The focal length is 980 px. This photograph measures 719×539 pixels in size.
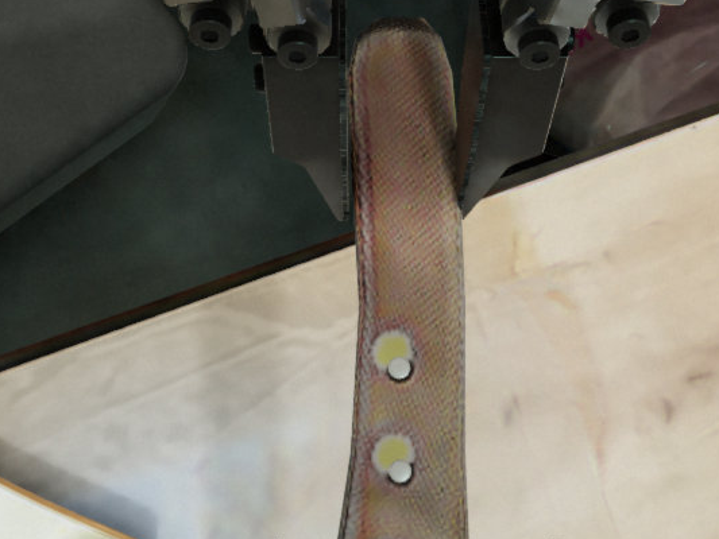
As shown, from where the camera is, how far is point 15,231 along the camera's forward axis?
120.4 centimetres

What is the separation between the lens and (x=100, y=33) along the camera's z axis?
1006 millimetres

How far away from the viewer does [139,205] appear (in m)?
1.258

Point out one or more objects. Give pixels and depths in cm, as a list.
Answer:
- long knife [404, 450]: 19.2 cm

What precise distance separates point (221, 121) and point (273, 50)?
1.177m

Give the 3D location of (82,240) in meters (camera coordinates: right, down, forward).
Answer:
(-0.347, -0.038, 1.231)

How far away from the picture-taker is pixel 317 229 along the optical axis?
133.8 cm

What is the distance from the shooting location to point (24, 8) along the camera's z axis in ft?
3.220

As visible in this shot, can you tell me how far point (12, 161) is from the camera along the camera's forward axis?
3.173 feet

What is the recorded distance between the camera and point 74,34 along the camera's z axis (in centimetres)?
99.7

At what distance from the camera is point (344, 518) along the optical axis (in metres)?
0.194

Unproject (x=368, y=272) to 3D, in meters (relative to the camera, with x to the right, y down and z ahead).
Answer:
(0.002, 0.000, 0.195)

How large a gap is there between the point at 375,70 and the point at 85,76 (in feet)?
2.842
